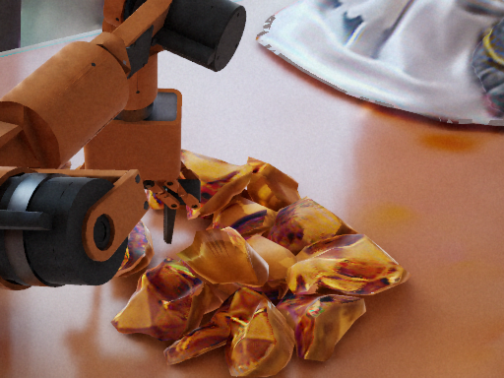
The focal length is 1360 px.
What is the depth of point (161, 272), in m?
1.237
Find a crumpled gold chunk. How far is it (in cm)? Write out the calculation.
Pixel: (304, 317)
Edge pixels: (319, 361), (321, 296)
Apparent size = sqrt((321 - 319)^2 + (361 - 296)^2) = 65 px
True size ≈ 5.9 cm
Distance from the camera = focal length * true size / apparent size = 1360 * 5.9 / 65 = 123.4 cm
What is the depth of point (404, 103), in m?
1.601
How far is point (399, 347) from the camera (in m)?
1.247
